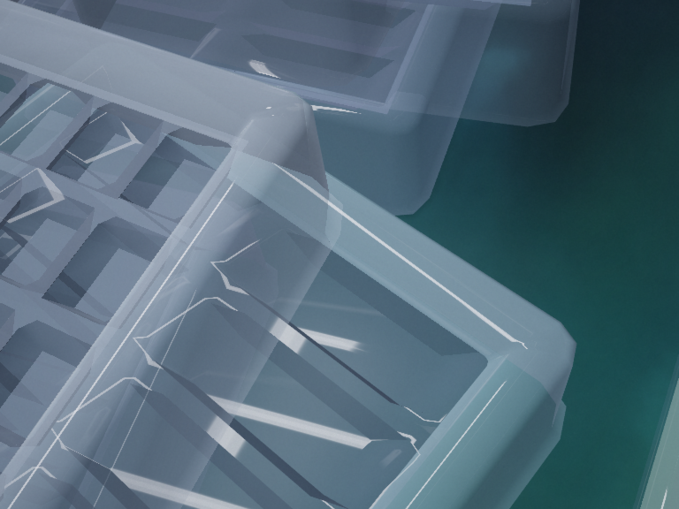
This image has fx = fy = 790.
How far from the camera would you say point (570, 488) is in cm? No need to be exact.
27
what is distance of point (649, 374) to the camera
[cm] No need to be exact.
29
What's the range from the camera to point (562, 205) in cm? No need to be exact.
33
What distance is point (559, 486) from the camera at in cm? No need to be exact.
27
What's the camera's distance to point (587, 278) in cm? No need to be exact.
31
Which has the lower depth value, point (639, 376) or point (595, 137)?
point (639, 376)
